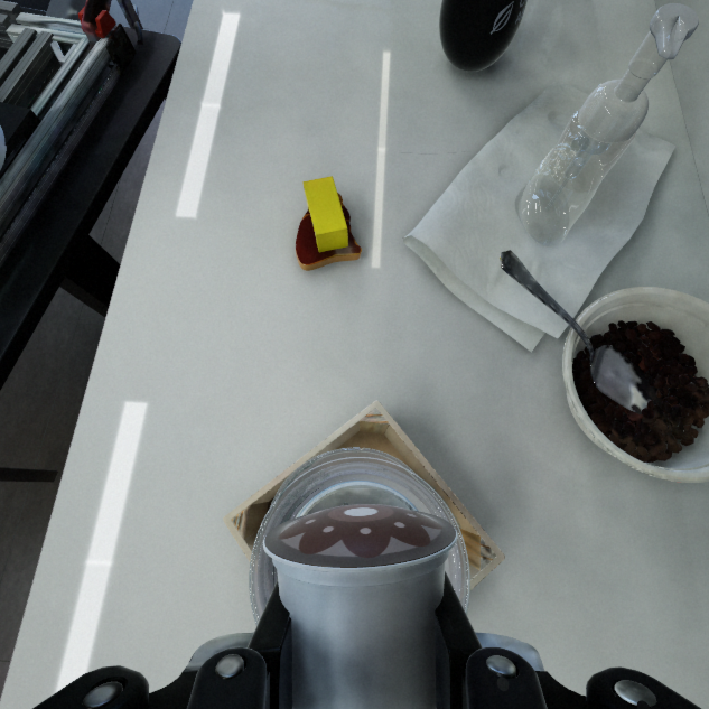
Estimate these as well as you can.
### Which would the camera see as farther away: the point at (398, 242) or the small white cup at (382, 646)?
Comparing the small white cup at (382, 646) and the point at (398, 242), the more distant object is the point at (398, 242).

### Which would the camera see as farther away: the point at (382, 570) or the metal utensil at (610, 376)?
Comparing the metal utensil at (610, 376) and the point at (382, 570), the more distant object is the metal utensil at (610, 376).

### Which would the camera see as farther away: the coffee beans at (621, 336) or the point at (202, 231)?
Comparing the point at (202, 231) and the coffee beans at (621, 336), the more distant object is the point at (202, 231).

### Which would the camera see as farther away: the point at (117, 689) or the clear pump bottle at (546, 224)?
Comparing the clear pump bottle at (546, 224) and the point at (117, 689), the more distant object is the clear pump bottle at (546, 224).

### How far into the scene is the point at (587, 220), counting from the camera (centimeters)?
The estimated depth of the point at (587, 220) from the camera is 41.0 cm.

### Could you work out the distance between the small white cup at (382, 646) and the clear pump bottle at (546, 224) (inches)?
The direct distance between the small white cup at (382, 646) and the clear pump bottle at (546, 224) works out to 15.3 in.

